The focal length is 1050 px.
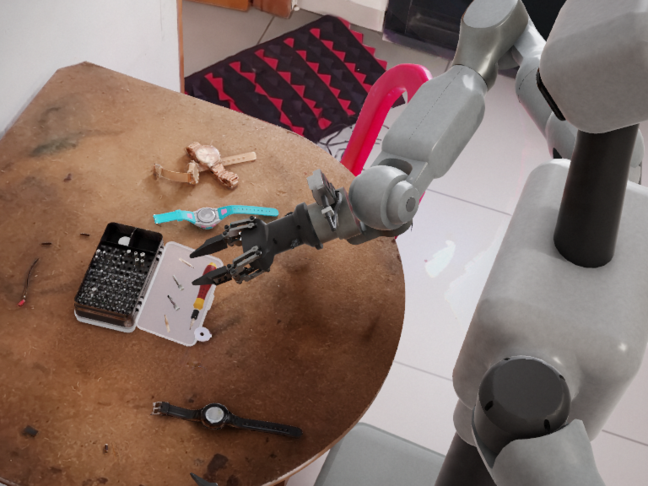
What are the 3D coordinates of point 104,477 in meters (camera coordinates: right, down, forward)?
(-0.301, 0.322, 1.444)

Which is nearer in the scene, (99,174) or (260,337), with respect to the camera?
(260,337)

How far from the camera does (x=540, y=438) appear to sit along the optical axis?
111.3cm

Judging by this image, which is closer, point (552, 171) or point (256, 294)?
point (552, 171)

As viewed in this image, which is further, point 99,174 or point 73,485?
point 99,174

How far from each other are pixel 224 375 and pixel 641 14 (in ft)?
2.719

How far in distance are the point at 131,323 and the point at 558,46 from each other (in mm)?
801

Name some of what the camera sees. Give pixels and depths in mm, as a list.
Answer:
- rose gold link watch (197, 153): 1790 mm
- beige strap watch (192, 175): 1751 mm
- turquoise digital watch (192, 219): 1709 mm
- black watch (218, 421): 1489 mm

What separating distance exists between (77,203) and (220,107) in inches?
12.86

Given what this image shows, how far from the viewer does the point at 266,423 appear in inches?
59.56

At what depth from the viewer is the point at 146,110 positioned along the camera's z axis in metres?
1.872

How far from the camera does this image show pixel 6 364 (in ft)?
5.043

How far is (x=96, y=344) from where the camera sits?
61.86 inches

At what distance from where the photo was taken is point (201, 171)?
1.796 metres

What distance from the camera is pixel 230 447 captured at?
148.9 cm

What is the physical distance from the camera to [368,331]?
162.9 cm

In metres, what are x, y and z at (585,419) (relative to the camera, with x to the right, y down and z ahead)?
(0.312, 0.211, 1.256)

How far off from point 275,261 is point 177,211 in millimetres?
178
